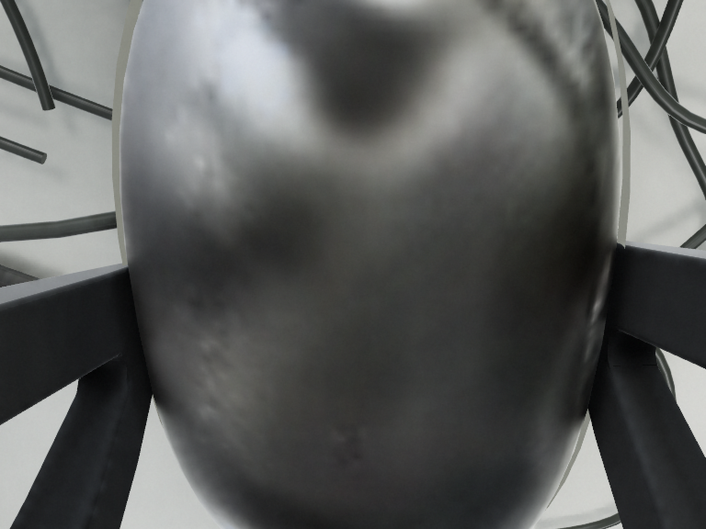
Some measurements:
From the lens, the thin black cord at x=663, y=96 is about 13.1 centimeters away.
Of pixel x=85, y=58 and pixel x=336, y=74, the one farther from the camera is pixel x=85, y=58.
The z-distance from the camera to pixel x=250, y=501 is 9.1 centimeters.
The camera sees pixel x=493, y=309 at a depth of 7.3 centimeters.
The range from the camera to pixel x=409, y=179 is 6.8 centimeters.
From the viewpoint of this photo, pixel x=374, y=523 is 8.8 centimeters away.
